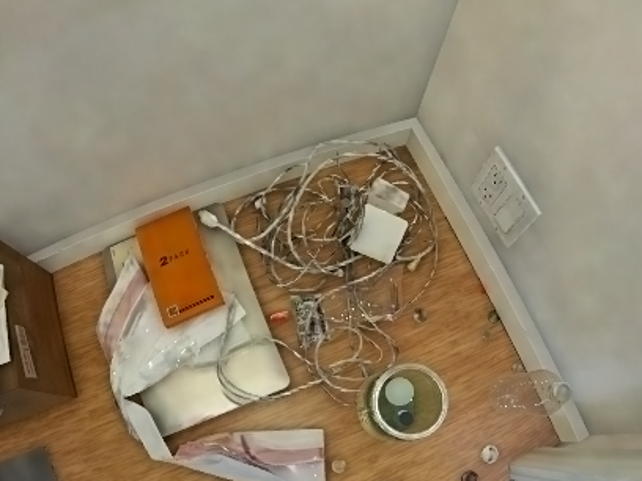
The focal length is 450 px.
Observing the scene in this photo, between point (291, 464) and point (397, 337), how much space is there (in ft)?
0.800

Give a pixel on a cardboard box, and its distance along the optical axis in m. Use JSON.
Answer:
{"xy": [44, 348], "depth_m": 0.550}

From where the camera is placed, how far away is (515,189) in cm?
53.8

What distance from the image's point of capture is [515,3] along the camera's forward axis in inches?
16.40

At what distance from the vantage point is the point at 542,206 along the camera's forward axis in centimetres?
50.6

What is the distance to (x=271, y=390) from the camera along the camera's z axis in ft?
1.986

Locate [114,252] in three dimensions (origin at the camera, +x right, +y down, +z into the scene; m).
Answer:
(-0.337, 0.014, 0.679)

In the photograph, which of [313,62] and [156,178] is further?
[156,178]

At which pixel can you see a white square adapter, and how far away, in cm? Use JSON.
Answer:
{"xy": [368, 241], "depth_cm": 66.4}

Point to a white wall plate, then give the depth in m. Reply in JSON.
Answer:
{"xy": [491, 194], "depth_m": 0.594}

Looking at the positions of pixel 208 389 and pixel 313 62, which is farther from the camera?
pixel 208 389

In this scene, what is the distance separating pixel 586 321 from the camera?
0.485 meters

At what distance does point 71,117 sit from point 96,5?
5.83 inches

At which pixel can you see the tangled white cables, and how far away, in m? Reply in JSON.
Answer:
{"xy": [203, 217], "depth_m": 0.669}

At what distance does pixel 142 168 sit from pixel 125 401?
1.064 feet

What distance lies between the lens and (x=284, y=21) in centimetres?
46.1

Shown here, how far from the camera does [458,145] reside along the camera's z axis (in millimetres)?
648

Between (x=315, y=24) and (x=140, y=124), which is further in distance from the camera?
(x=140, y=124)

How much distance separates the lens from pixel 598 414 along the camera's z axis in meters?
0.504

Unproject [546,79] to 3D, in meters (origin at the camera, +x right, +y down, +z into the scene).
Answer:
(0.236, -0.180, 0.419)

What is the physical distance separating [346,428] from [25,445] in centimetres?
52.4
